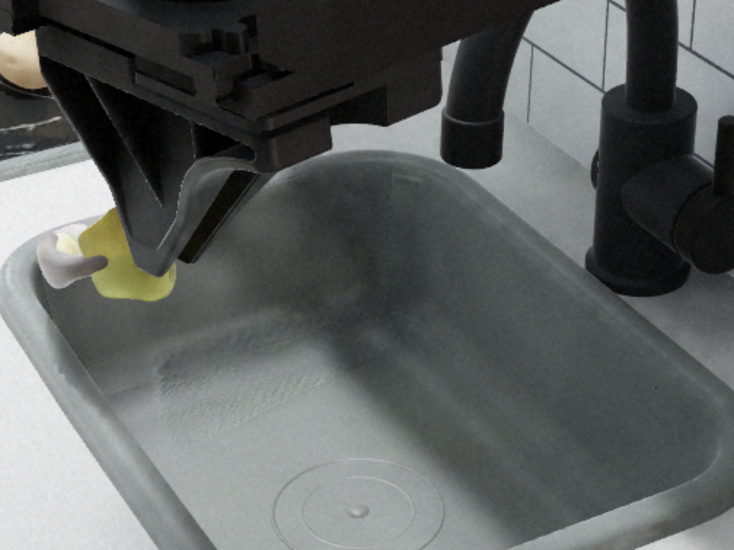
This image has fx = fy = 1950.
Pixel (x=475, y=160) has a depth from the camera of 0.57 m.
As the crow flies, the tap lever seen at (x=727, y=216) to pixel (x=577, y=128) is 0.13 m.
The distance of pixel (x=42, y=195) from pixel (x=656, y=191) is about 0.24 m.
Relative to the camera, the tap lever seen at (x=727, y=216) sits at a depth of 0.62 m.
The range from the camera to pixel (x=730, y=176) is 0.62 m.
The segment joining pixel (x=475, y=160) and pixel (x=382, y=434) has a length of 0.17 m.
